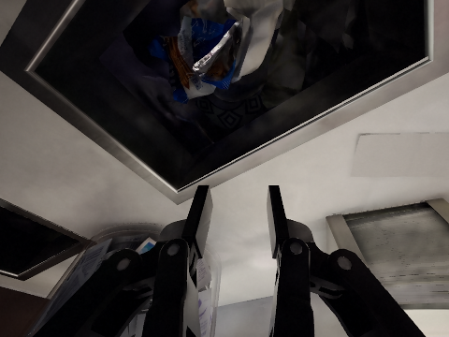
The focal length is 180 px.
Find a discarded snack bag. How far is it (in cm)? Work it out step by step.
Location: (214, 55)
Edge pixels: (169, 71), (242, 33)
Apparent size = sqrt((242 - 169)^2 + (71 - 33)^2) = 82 px
Physical size ≈ 12.7 cm
Depth = focal length * physical size / apparent size = 180 * 12.7 / 82 = 27.9 cm
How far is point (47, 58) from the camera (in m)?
0.138
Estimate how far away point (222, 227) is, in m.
0.263
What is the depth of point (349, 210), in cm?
23.5
